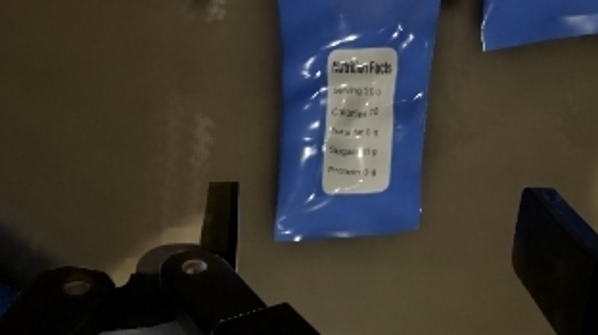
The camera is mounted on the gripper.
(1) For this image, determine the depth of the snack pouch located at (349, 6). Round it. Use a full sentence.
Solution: From where the picture was taken, the snack pouch located at (349, 6) is about 20 cm away.
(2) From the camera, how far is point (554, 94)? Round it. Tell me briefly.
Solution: The camera is separated from point (554, 94) by 22 cm.
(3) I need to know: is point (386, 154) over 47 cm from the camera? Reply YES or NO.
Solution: NO
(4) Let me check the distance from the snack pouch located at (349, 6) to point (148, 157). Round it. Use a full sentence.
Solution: The actual distance between the snack pouch located at (349, 6) and point (148, 157) is close to 8 cm.
